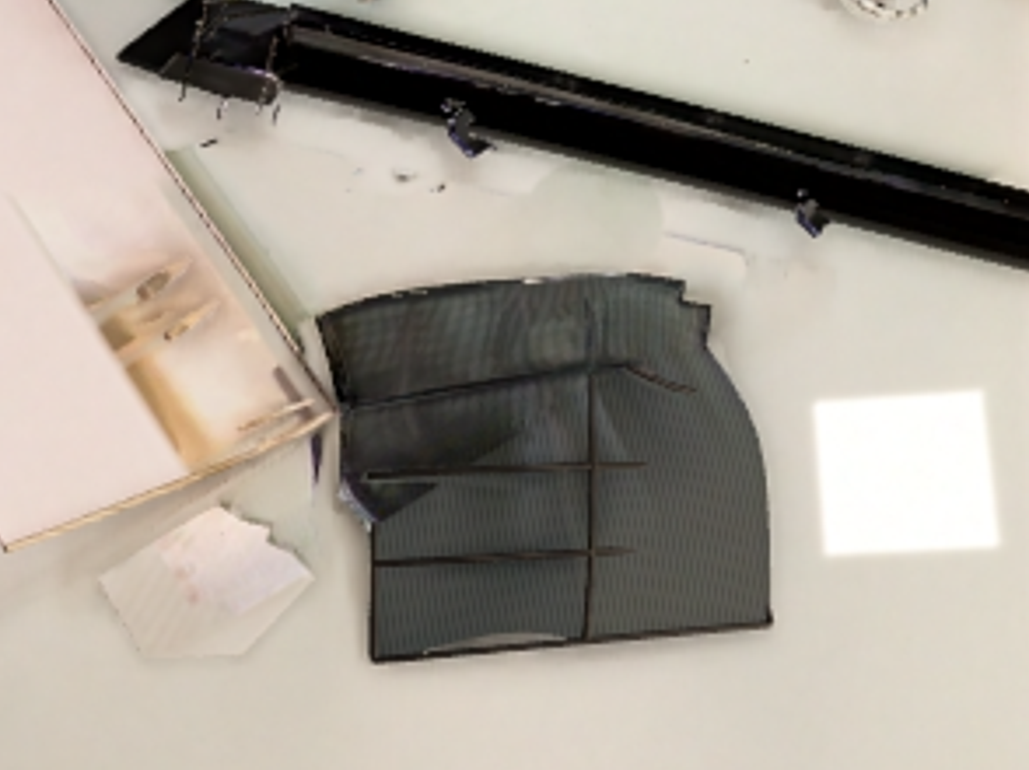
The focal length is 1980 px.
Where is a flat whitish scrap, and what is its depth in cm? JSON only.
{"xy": [190, 575], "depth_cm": 139.3}
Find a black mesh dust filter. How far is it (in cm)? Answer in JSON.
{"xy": [502, 463], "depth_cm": 143.8}
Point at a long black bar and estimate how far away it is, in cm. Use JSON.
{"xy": [400, 64], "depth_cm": 152.7}
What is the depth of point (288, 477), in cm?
143.4
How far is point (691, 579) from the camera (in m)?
1.428
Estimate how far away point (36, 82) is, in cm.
152.9
